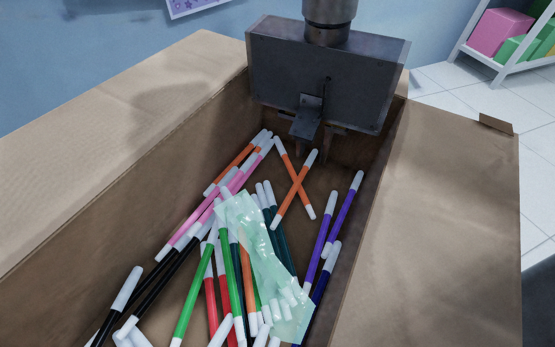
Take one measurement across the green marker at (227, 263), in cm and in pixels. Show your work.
Real span ≈ 11.6 cm
Edge pixels: (220, 219), (241, 341)
Span in the image = √((241 − 220)² + (341 − 219)²) = 124 px
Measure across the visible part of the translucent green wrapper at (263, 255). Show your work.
Real span ≈ 15.3 cm
Edge pixels: (236, 194), (301, 341)
Span in the image = √((301 − 236)² + (341 − 194)²) = 161 px
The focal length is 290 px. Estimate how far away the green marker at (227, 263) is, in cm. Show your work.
Distance = focal length × real span ÷ span in the image = 290 × 11.6 ÷ 124 = 27.1 cm
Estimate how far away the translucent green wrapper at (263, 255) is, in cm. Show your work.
Distance = focal length × real span ÷ span in the image = 290 × 15.3 ÷ 161 = 27.6 cm
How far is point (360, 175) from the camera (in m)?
0.39
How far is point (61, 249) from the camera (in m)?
0.19
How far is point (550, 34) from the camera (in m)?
1.58
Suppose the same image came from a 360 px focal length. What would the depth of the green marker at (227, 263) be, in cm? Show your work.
Distance = focal length × real span ÷ span in the image = 360 × 11.6 ÷ 124 = 33.7 cm
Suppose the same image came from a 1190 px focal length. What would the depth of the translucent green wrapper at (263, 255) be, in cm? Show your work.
Distance = focal length × real span ÷ span in the image = 1190 × 15.3 ÷ 161 = 113.1 cm
